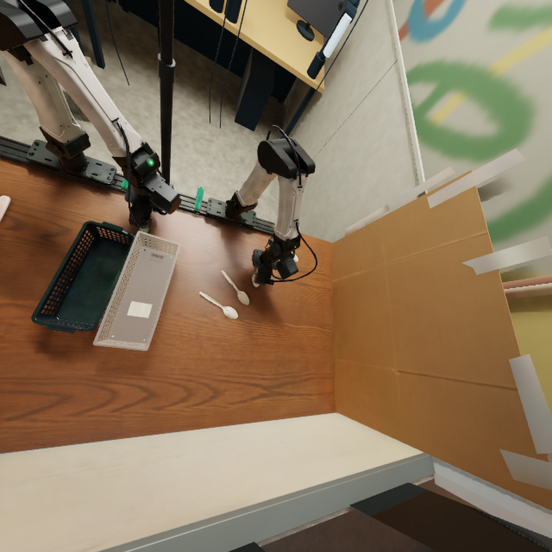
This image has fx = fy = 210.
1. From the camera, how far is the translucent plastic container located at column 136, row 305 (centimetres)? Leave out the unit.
67.1
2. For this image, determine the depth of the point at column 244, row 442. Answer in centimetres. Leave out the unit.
60.9
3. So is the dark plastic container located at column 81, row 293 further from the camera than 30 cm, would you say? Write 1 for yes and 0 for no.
1
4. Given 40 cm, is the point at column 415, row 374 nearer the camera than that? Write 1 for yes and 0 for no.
0
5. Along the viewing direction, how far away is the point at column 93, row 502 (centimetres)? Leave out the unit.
36.6
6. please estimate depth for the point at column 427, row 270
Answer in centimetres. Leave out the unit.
68.2
